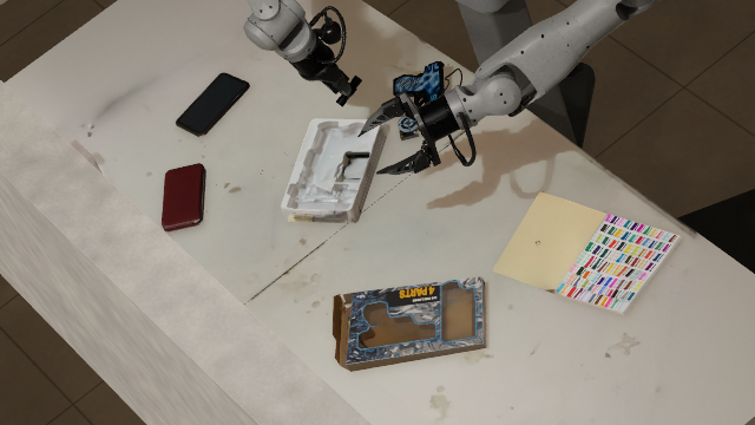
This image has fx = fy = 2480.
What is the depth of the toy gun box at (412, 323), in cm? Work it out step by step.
True size ~ 29.1 cm
Endpoints: (332, 334), (485, 314)
Apparent size = sqrt((485 - 332)**2 + (334 - 314)**2) = 154 px
Distance = focal length * true size / apparent size = 2480 * 29.1 / 154 = 468.6 cm
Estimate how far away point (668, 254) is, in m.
4.508
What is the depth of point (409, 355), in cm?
449.4
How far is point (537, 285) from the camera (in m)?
4.546
